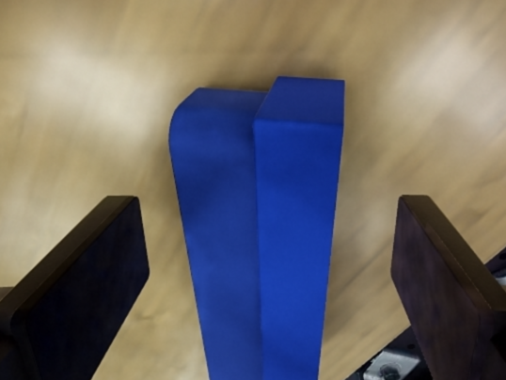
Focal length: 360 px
The gap between the jaw tips and point (410, 92) is about 0.057 m.
In the left-right direction, point (63, 24) is displaced from the claw by 0.055 m left.
The fingertips would come level with point (63, 24) after a forward move of 0.023 m.
Pointing the TCP at point (63, 24) means moving it in the image up.
